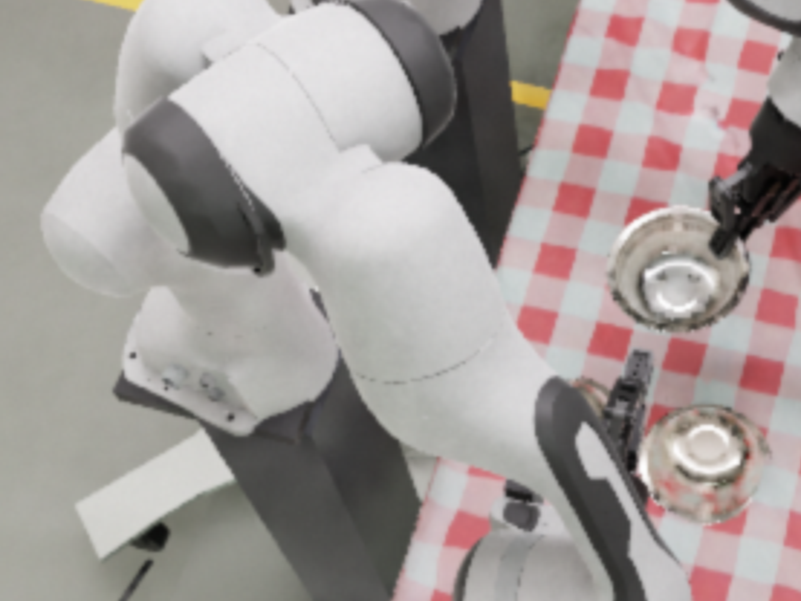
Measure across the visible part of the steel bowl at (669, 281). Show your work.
True span ≈ 13.3 cm
Opposite edges: (607, 268), (751, 268)
Span in pixels = 751 − 607 = 144 px
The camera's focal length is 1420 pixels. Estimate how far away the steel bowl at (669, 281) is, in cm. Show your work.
Distance = focal length × true span / span in pixels = 1420 × 13.3 / 144 = 131.2 cm
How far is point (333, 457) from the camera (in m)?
1.55
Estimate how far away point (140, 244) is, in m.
1.12
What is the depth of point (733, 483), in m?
1.38
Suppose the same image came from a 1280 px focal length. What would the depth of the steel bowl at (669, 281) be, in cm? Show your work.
Distance = focal length × true span / span in pixels = 1280 × 13.3 / 144 = 118.2 cm
